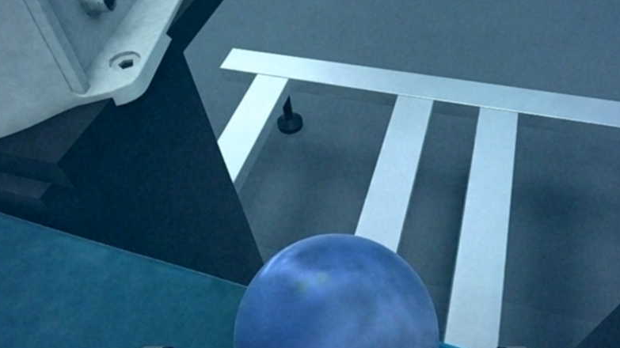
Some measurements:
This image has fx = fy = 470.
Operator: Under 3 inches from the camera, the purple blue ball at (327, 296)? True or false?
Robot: false
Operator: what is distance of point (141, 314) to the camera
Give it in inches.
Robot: roughly 7.5 inches
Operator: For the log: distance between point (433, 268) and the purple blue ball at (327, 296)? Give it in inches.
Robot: roughly 36.0 inches
